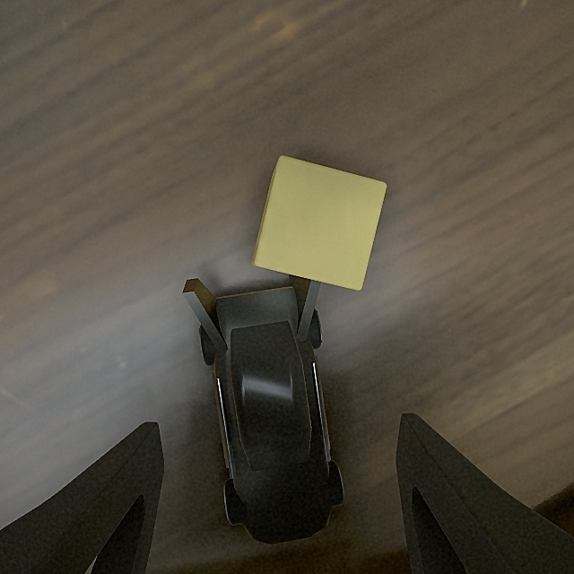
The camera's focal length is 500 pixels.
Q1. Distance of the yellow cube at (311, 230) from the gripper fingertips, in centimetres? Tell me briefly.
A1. Looks like 4.7 centimetres.

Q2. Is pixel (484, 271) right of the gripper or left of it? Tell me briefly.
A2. Pretty sure it's right.

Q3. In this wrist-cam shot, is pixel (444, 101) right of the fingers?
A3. Yes

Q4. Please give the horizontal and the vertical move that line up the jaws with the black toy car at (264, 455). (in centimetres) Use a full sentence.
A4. Move the gripper 0.4 centimetres to the left and 1.4 centimetres down.

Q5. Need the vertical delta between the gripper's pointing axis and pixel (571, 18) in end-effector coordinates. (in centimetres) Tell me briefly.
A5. Shift 8.3 centimetres up to line up.

